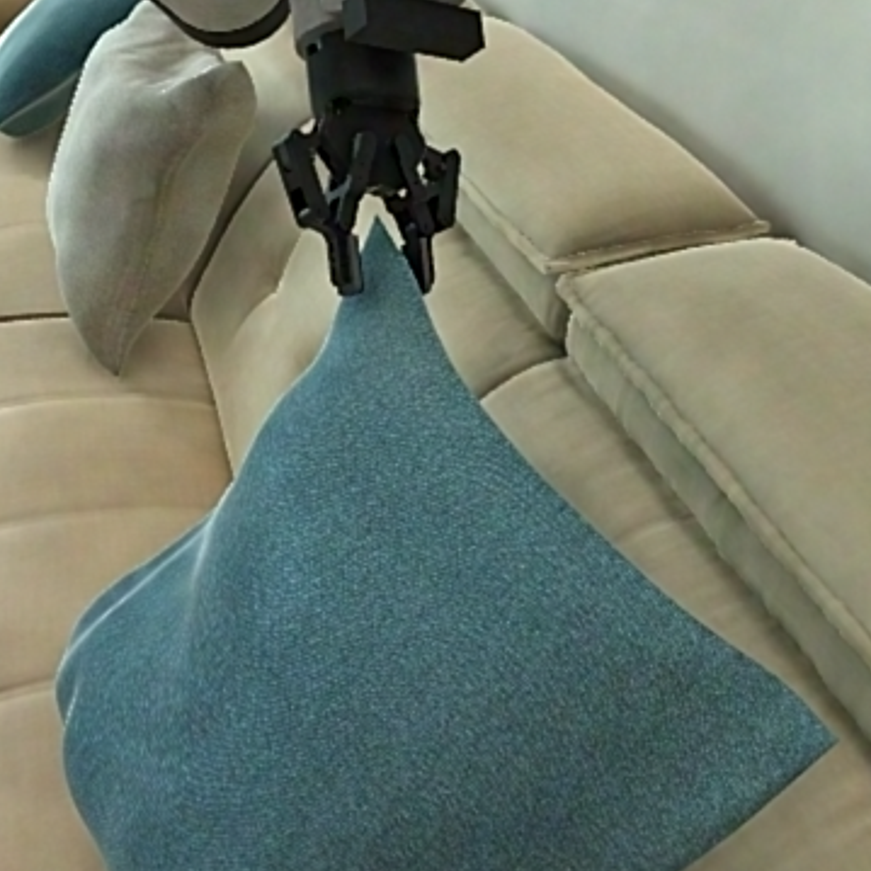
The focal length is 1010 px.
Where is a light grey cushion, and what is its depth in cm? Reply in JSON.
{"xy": [173, 117], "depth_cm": 108.4}
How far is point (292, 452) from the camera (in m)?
0.565
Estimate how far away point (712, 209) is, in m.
0.807
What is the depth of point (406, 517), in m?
0.509
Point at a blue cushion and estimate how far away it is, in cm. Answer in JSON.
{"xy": [360, 612], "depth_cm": 48.2}
